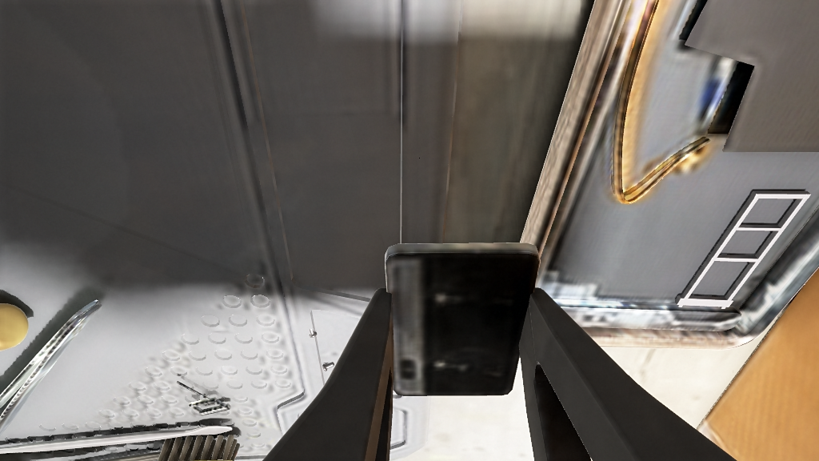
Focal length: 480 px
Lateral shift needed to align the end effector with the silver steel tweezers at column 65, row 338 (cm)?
About 10.6 cm to the left.
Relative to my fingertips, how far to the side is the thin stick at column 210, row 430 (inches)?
Should be 3.3 in to the left.
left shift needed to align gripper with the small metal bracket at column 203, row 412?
Yes
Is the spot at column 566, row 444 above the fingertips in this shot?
No.
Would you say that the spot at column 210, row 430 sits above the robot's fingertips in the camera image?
No.
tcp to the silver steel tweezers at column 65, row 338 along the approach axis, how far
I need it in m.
0.016 m or so.
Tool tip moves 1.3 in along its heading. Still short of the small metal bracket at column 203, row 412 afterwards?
No
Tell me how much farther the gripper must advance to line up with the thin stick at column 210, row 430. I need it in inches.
Looks like 0.9 in.
